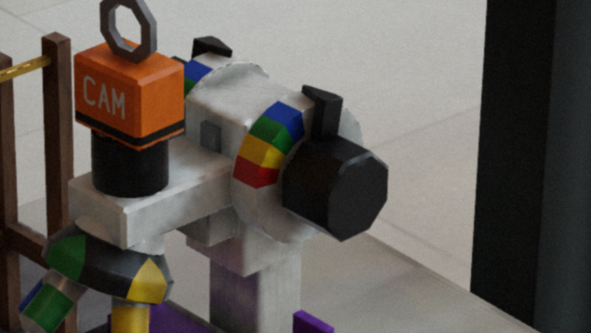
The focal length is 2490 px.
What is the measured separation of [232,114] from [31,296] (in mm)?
117

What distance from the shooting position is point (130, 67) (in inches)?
39.61

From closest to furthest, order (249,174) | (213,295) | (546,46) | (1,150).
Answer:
(249,174), (213,295), (1,150), (546,46)

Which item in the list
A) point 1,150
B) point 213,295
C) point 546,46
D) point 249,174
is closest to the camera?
point 249,174

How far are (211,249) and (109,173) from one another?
8.7 centimetres

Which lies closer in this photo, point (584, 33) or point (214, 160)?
point (214, 160)

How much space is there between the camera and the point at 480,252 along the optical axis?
4.622 feet

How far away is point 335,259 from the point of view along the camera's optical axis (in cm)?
138.5

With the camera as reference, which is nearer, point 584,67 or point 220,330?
point 220,330

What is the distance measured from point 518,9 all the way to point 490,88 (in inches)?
2.18

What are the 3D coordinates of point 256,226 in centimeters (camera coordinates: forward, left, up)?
(105.9, 1.6, -2.6)

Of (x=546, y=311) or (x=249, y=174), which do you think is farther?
(x=546, y=311)

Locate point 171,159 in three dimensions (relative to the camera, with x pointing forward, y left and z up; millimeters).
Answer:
(1057, 53, 3)

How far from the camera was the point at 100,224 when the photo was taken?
102.9cm

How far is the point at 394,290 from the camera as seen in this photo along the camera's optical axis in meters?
1.355

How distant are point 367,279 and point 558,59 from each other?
16.1 centimetres

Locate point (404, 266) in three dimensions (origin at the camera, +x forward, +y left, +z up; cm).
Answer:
(137.9, -6.0, -5.5)

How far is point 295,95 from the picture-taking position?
3.475 ft

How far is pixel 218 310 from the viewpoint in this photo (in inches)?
44.19

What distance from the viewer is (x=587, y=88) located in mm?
1348

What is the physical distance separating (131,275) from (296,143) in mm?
91

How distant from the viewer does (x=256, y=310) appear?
3.617 ft

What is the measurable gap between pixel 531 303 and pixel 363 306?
0.107 metres
